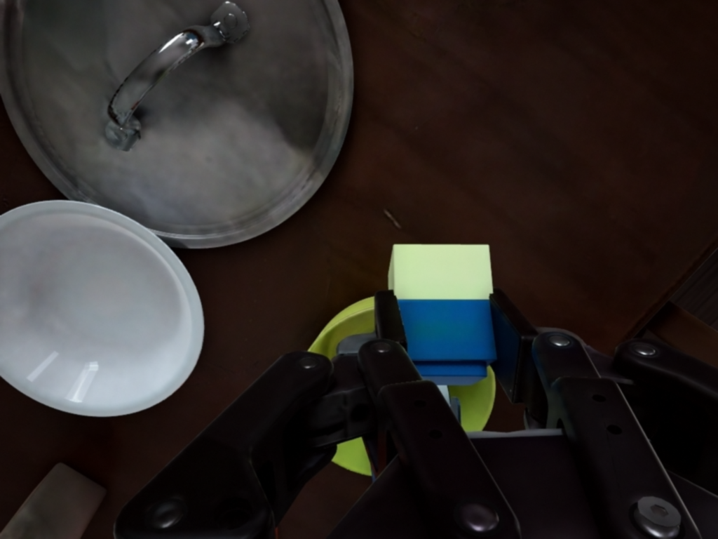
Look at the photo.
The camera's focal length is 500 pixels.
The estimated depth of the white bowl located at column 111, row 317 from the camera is 32.5 centimeters.
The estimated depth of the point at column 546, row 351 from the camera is 12.1 centimeters.
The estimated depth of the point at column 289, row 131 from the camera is 28.4 centimeters.
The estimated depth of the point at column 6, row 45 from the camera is 26.5 centimeters.
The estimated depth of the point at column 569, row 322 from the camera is 33.9 centimeters.
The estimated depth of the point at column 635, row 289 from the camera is 33.2 centimeters.
